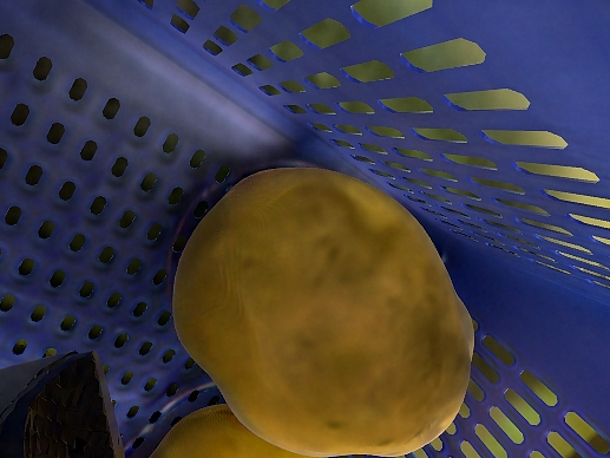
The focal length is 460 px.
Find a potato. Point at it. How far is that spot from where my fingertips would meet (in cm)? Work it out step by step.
Where the fingertips would meet: at (388, 426), depth ≈ 10.1 cm
Potato: at (303, 357), depth ≈ 8.8 cm
Forward = object depth − fingertip depth = 8.8 − 10.1 = -1.3 cm
Right of the fingertips ≈ -1.7 cm
Down from the fingertips ≈ -1.7 cm
Distance = √(forward² + right² + down²) = √((-1.3)² + (-1.7)² + (-1.7)²) = 2.7 cm
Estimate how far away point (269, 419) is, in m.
0.11
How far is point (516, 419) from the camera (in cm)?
13.3
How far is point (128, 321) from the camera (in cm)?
13.6
